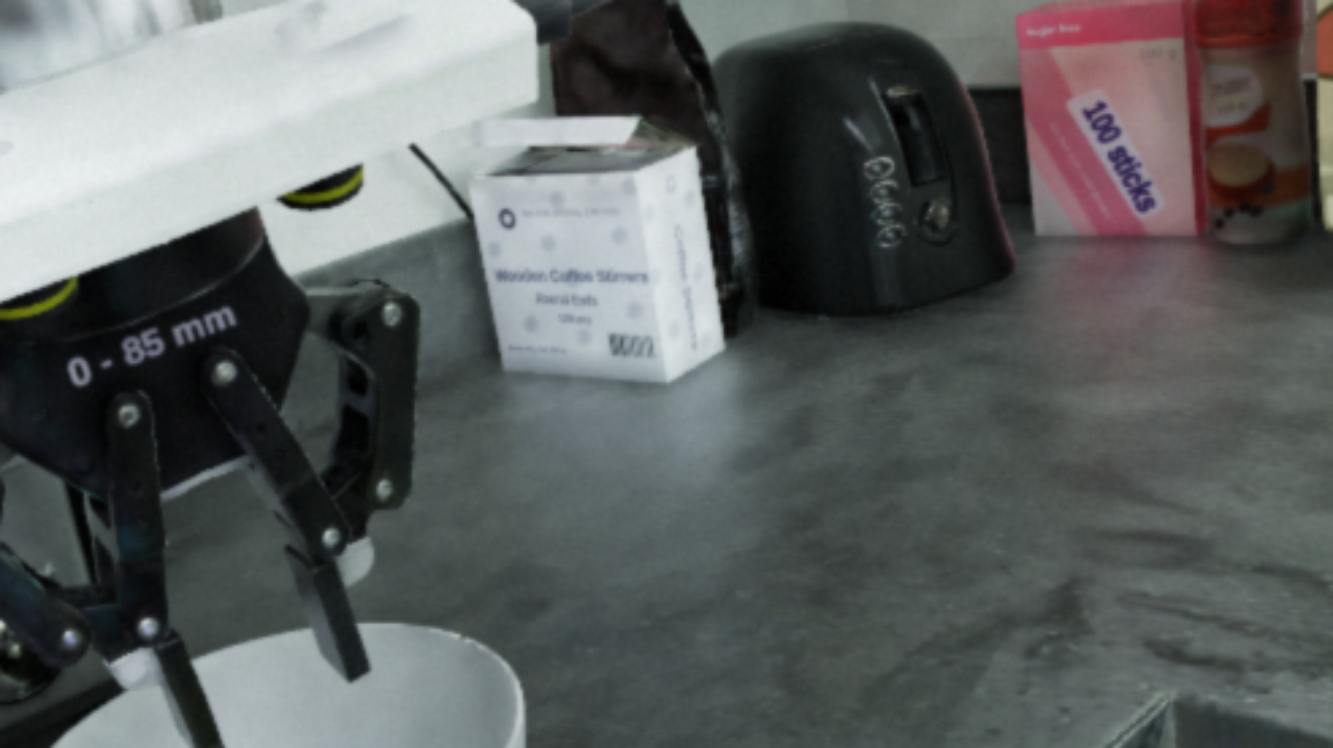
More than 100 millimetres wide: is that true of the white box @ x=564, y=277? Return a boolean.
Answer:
True
